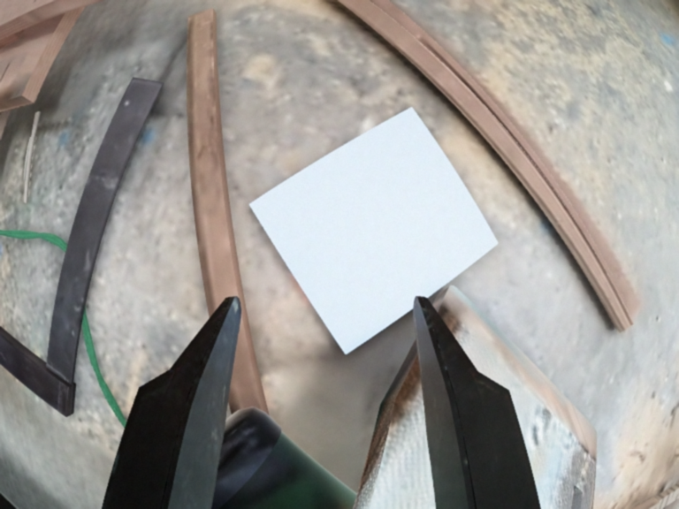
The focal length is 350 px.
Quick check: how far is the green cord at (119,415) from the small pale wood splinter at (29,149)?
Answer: About 26.9 cm, straight-line.
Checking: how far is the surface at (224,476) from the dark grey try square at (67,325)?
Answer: About 21.1 cm, straight-line.
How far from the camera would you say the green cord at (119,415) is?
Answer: Roughly 22.6 cm from the viewpoint.
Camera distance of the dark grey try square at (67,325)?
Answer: I'd estimate 22.5 cm.
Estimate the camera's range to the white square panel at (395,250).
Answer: The white square panel at (395,250) sits about 22.5 cm away.
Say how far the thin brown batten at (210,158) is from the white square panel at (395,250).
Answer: About 14.6 cm, straight-line.
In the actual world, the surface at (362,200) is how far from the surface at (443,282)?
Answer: I'd say 7.7 cm.
